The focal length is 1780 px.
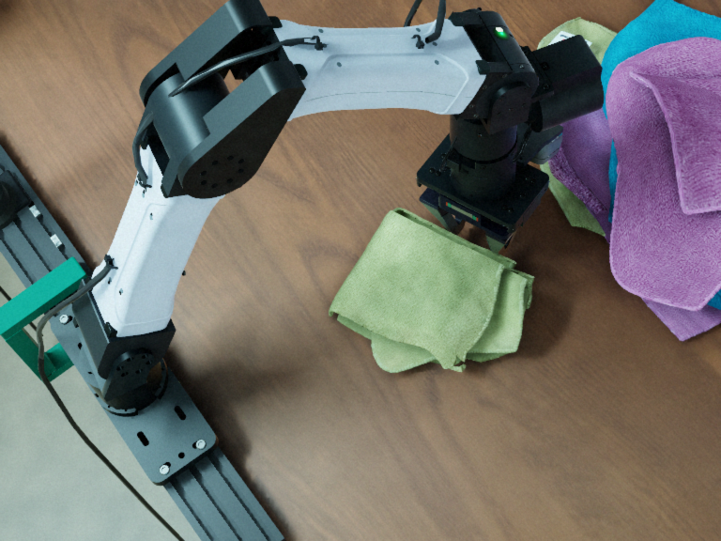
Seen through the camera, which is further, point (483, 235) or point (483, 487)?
point (483, 235)

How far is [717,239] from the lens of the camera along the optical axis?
1.558 metres

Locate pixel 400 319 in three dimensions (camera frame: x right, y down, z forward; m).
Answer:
(0.036, 0.044, 1.598)

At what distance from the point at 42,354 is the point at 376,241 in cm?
34.0

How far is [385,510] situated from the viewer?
1564mm

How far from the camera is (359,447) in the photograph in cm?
159.3

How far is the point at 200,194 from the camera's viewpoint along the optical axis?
1324 mm

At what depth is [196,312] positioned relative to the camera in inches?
66.07

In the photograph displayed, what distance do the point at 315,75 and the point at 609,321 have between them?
447 millimetres

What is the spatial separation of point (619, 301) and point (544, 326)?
0.071 metres

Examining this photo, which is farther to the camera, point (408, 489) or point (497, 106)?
point (408, 489)

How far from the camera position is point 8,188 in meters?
1.737

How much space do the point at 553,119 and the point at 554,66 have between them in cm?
4.7

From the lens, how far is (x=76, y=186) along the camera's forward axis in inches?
69.28

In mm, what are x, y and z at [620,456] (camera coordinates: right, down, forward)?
(226, 162, 1548)

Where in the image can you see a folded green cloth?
(480, 303)

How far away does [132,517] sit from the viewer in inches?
94.45

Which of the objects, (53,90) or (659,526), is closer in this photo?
(659,526)
